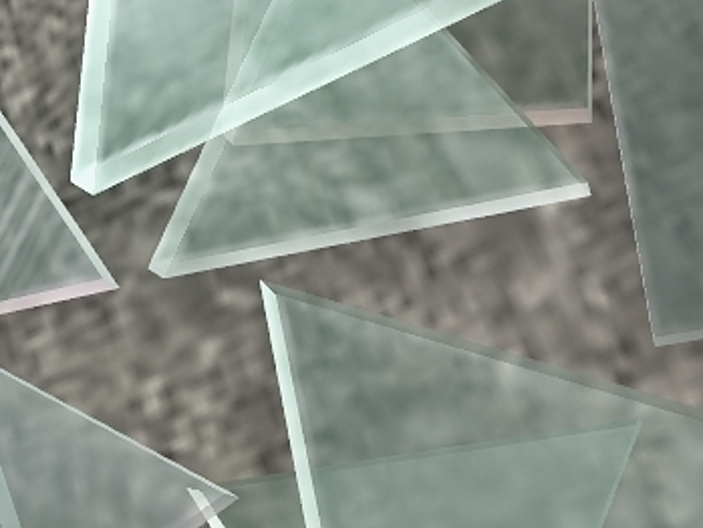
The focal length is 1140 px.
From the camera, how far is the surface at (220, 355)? About 6.1 in.
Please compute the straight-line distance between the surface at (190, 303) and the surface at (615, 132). About 2.4 in.
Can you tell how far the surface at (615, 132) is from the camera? About 5.8 in.
